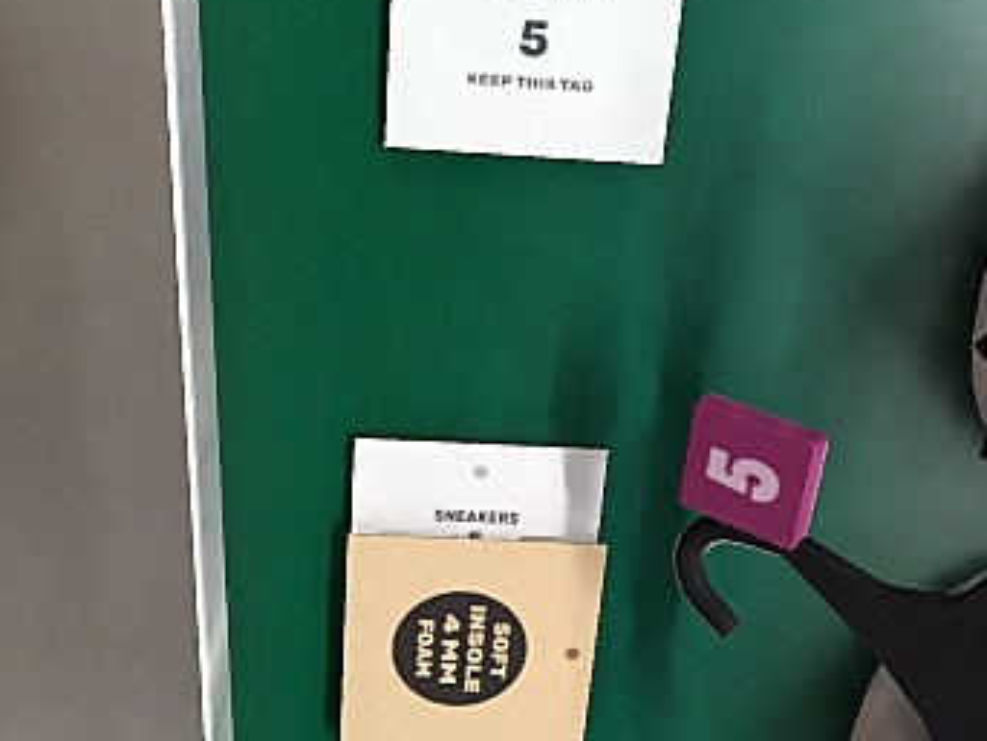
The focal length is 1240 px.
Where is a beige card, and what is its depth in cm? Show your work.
Pixel: (417, 661)
Opposite edges: (343, 640), (593, 650)
Size in pixels = sqrt((593 - 343)**2 + (650 - 640)**2) = 250 px
Physical size ~ 4.8 cm
Distance from the camera = focal length * physical size / size in pixels = 1240 * 4.8 / 250 = 23.8 cm
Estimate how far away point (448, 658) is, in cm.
23.8
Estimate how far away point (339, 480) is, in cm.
22.9
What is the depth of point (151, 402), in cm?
20.0
